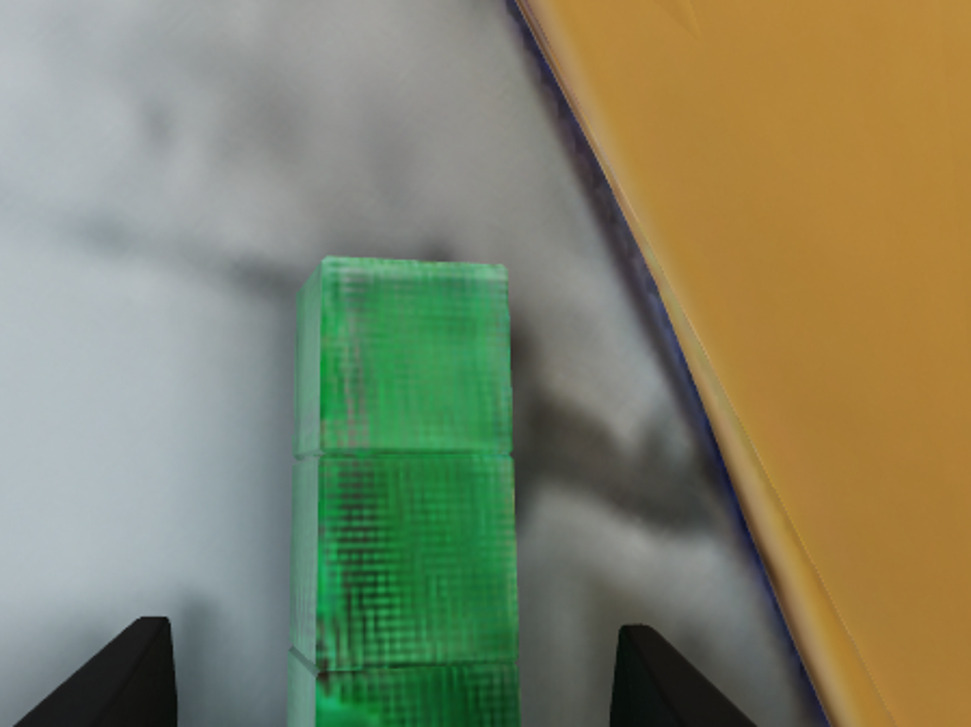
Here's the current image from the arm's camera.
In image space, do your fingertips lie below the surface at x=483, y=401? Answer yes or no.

Yes

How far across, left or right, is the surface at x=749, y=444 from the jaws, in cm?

4.3 cm right

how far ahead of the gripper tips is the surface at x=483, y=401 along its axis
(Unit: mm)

13 mm

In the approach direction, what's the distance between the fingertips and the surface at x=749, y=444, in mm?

28 mm

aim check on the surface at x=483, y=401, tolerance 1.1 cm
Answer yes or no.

No

